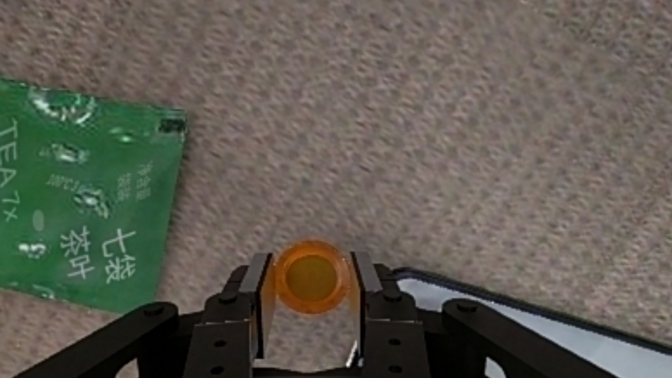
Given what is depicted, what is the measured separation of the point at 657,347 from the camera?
0.680ft

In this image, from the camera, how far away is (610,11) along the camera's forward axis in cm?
18.4

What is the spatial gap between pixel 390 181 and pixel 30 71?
0.16 meters

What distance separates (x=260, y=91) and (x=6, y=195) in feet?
0.40

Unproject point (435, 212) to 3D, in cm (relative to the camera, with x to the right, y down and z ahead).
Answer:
(4.4, 1.1, 19.6)

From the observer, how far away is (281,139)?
0.612 feet

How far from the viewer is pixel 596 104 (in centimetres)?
19.1

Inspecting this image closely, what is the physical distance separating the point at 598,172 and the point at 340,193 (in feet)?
0.37

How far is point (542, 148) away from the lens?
0.634 ft

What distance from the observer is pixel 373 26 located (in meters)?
0.18

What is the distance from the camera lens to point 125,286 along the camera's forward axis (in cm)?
19.1

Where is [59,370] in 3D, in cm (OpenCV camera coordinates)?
(-5.7, 3.7, 8.1)

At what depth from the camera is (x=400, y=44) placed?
0.597 ft

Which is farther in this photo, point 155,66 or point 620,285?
point 620,285

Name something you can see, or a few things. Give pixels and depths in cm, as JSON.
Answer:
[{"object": "green packet", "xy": [47, 236], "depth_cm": 18.1}]

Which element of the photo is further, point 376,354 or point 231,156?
point 231,156

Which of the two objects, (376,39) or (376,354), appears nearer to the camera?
(376,354)

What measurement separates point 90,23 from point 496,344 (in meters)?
0.19
